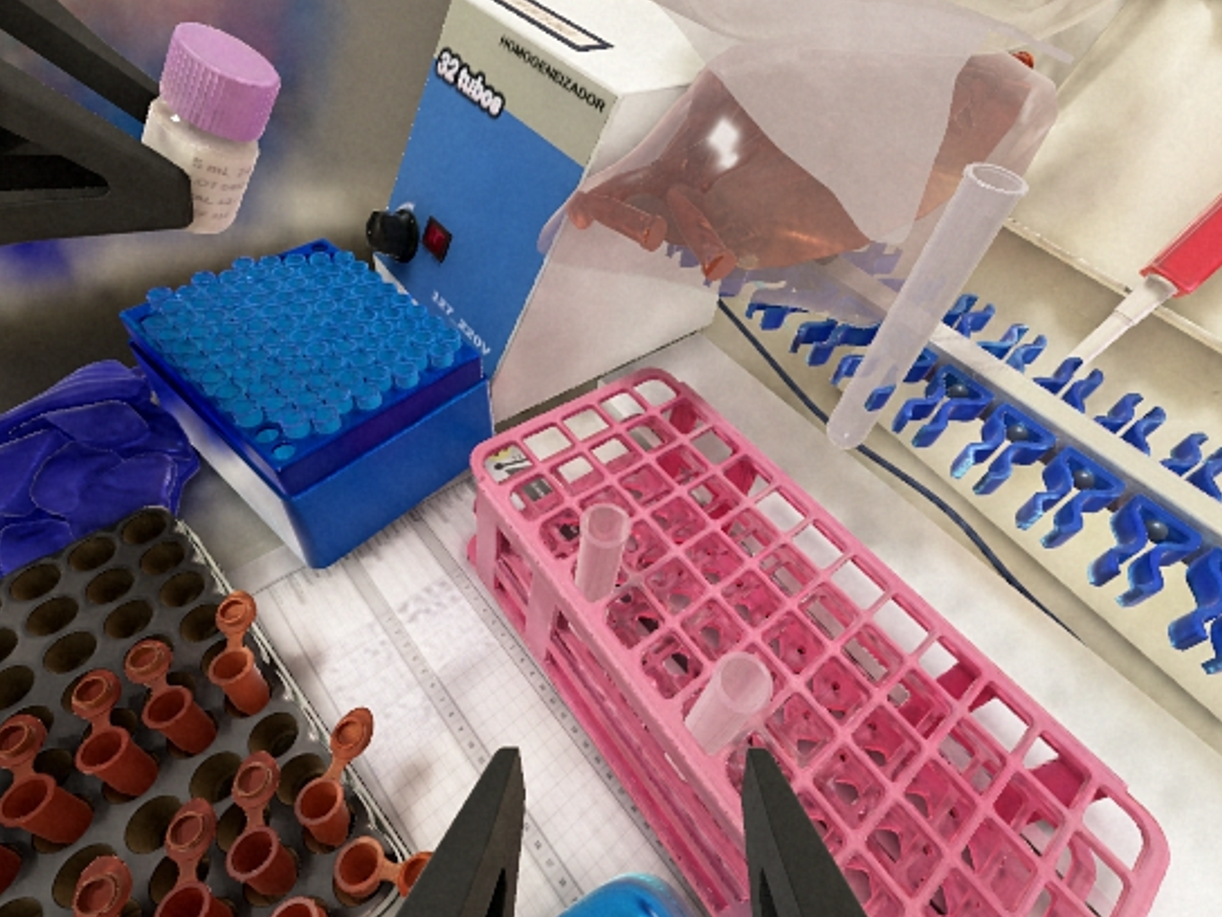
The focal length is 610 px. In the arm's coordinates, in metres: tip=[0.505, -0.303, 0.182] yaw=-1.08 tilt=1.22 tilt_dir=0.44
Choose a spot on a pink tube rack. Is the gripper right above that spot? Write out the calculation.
Pink tube rack: at (614, 670)
Where the gripper would land: (573, 879)
Offset right in the image: about 0.006 m
Offset up in the image: about 0.049 m
Image right, in the arm's axes = (cos(yaw), sin(yaw)) = (cos(-1.08), sin(-1.08)) = (0.471, -0.882)
Image up, in the arm's axes = (-sin(yaw), cos(yaw)) = (0.882, 0.471)
Move = offset right * image right + offset up * image up = 0.006 * (0.471, -0.882) + 0.049 * (0.882, 0.471) = (0.046, 0.018) m
New position = tip + move = (0.505, -0.303) + (0.046, 0.018) = (0.551, -0.285) m
Distance to move = sqrt(0.046^2 + 0.018^2) = 0.049 m
Lined up (within 0.02 m)? 0.049 >= 0.02, so no
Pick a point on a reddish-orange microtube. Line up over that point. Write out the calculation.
Reddish-orange microtube: at (362, 859)
Where the gripper would land: (573, 879)
Offset right in the image: about -0.066 m
Offset up in the image: about 0.001 m
Image right, in the arm's axes = (cos(yaw), sin(yaw)) = (cos(-1.08), sin(-1.08)) = (0.471, -0.882)
Image up, in the arm's axes = (-sin(yaw), cos(yaw)) = (0.882, 0.471)
Move = offset right * image right + offset up * image up = -0.066 * (0.471, -0.882) + 0.001 * (0.882, 0.471) = (-0.030, 0.059) m
New position = tip + move = (0.505, -0.303) + (-0.030, 0.059) = (0.475, -0.244) m
Distance to move = sqrt((-0.030)^2 + 0.059^2) = 0.066 m
Lined up before the move (within 0.02 m)? 0.066 >= 0.02, so no
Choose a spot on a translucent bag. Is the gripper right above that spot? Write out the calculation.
Translucent bag: at (888, 23)
Where the gripper would land: (573, 879)
Offset right in the image: about 0.070 m
Offset up in the image: about 0.197 m
Image right, in the arm's axes = (cos(yaw), sin(yaw)) = (cos(-1.08), sin(-1.08)) = (0.471, -0.882)
Image up, in the arm's axes = (-sin(yaw), cos(yaw)) = (0.882, 0.471)
Move = offset right * image right + offset up * image up = 0.070 * (0.471, -0.882) + 0.197 * (0.882, 0.471) = (0.207, 0.031) m
New position = tip + move = (0.505, -0.303) + (0.207, 0.031) = (0.712, -0.272) m
Distance to move = sqrt(0.207^2 + 0.031^2) = 0.209 m
Lined up (within 0.02 m)? 0.209 >= 0.02, so no
